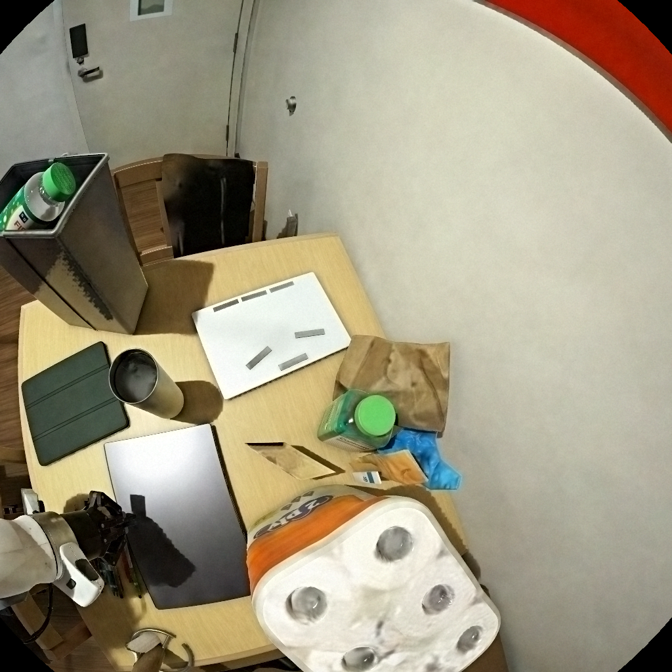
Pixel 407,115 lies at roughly 42.6 cm from the camera.
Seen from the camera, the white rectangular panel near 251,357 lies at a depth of 58.6 cm.
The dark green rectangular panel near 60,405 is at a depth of 42.4 cm.
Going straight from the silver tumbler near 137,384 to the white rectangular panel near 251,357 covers 23.2 cm.
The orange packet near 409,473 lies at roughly 38.7 cm from the camera.
